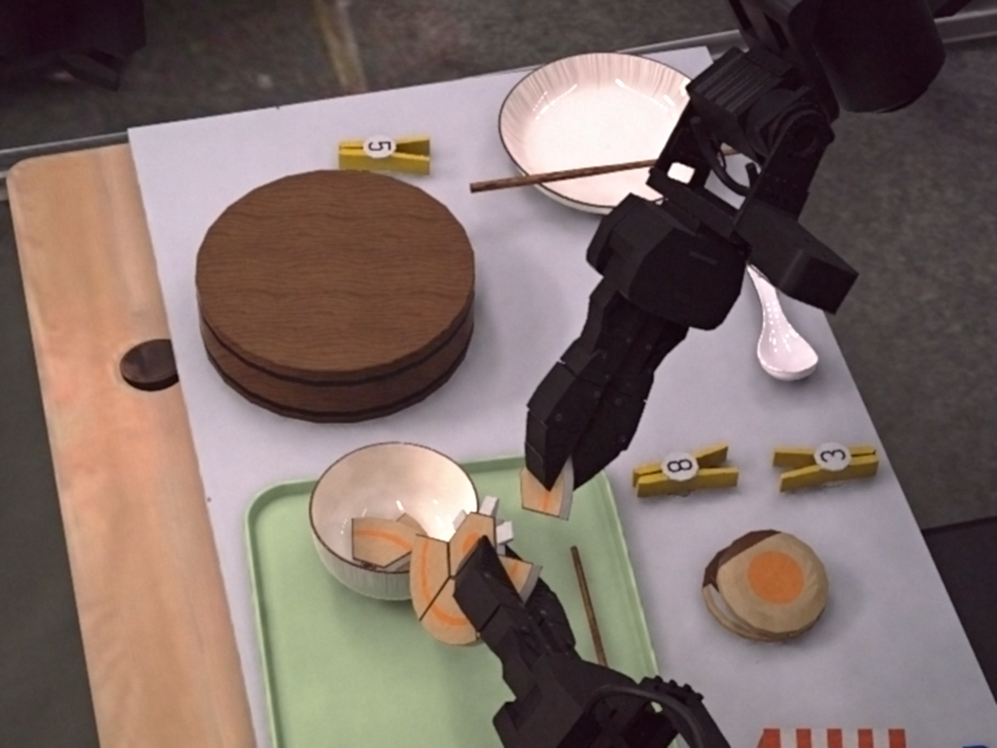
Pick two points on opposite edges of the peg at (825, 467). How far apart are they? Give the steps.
Real size ≈ 3.2 cm
Opposite edges: (823, 443), (827, 486)
Apparent size = √((827 − 823)² + (486 − 443)²) = 43 px
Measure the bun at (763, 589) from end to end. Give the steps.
Real size ≈ 8.4 cm
Opposite edges: (718, 621), (815, 554)
Apparent size = √((815 − 718)² + (621 − 554)²) = 118 px
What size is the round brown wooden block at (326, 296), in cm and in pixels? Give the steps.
Real size ≈ 20.5 cm
Opposite edges: (196, 296), (474, 296)
Apparent size = 474 − 196 = 278 px
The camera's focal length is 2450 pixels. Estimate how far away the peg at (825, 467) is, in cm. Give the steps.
Depth = focal length × real size ÷ apparent size = 2450 × 3.2 ÷ 43 = 182.3 cm
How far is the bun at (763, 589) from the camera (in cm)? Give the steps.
Depth = focal length × real size ÷ apparent size = 2450 × 8.4 ÷ 118 = 174.4 cm
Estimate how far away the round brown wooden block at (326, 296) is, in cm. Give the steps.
Depth = focal length × real size ÷ apparent size = 2450 × 20.5 ÷ 278 = 180.7 cm
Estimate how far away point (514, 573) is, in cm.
152.1
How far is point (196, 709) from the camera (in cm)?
166.6
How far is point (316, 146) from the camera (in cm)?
200.5
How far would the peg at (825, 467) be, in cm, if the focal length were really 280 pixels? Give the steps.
Depth = focal length × real size ÷ apparent size = 280 × 3.2 ÷ 43 = 20.8 cm
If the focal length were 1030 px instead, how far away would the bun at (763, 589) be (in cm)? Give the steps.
Depth = focal length × real size ÷ apparent size = 1030 × 8.4 ÷ 118 = 73.3 cm
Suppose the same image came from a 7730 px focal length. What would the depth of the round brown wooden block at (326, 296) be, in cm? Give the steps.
Depth = focal length × real size ÷ apparent size = 7730 × 20.5 ÷ 278 = 570.0 cm
